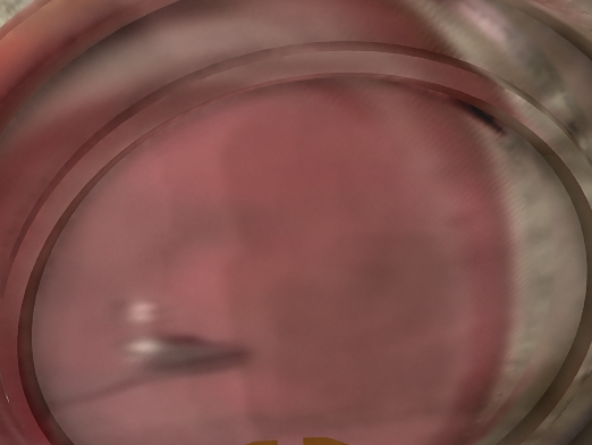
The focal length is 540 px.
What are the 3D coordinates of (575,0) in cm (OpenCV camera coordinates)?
(3.6, -2.8, 6.9)

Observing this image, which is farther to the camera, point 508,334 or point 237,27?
point 508,334

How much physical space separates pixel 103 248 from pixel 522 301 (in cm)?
8.0

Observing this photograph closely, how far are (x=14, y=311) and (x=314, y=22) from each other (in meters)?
0.067

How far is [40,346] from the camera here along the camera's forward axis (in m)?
0.098

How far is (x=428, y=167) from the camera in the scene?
0.090 m

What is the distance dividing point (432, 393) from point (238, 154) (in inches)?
2.72

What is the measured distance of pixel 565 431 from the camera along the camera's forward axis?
0.127 meters

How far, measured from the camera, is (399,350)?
10.9 centimetres

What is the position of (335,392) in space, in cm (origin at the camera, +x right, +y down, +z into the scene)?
(0.8, 3.5, 11.2)

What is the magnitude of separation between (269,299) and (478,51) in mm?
54

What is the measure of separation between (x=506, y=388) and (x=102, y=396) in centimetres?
8.5

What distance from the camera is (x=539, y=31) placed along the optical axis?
0.259ft

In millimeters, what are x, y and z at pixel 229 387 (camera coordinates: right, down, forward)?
(-13, 33, 108)

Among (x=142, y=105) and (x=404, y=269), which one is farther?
(x=404, y=269)

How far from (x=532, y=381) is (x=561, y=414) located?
1.3 centimetres

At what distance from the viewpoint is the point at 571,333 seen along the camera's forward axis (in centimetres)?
11.3

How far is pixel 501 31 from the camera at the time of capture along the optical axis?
0.257 ft

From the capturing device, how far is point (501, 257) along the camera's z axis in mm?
101

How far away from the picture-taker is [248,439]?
0.380 ft

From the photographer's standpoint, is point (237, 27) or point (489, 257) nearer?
point (237, 27)
